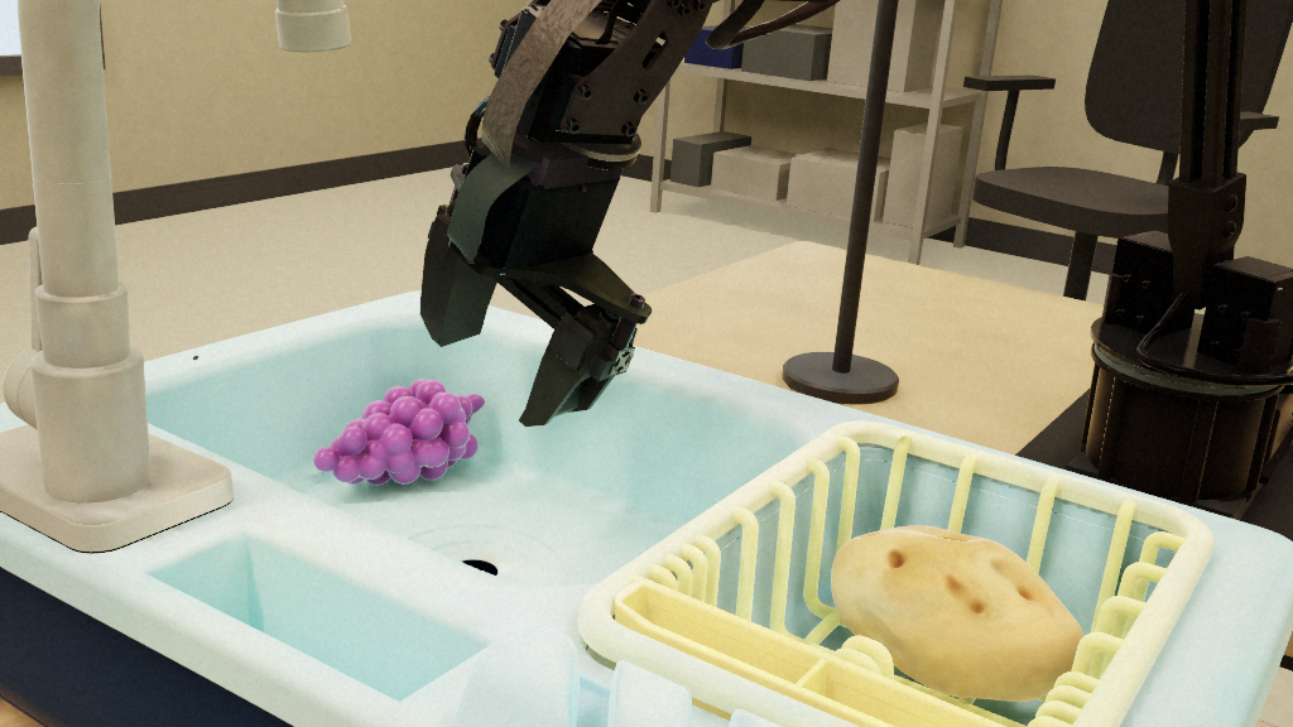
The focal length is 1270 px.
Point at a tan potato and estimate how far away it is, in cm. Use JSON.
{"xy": [977, 621], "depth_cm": 37.1}
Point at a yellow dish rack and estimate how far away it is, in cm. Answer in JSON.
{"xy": [677, 620], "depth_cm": 33.0}
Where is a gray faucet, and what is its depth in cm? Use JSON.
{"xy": [71, 365], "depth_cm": 34.1}
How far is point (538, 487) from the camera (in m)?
0.54
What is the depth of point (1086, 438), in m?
0.71
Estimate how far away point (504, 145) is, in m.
0.40
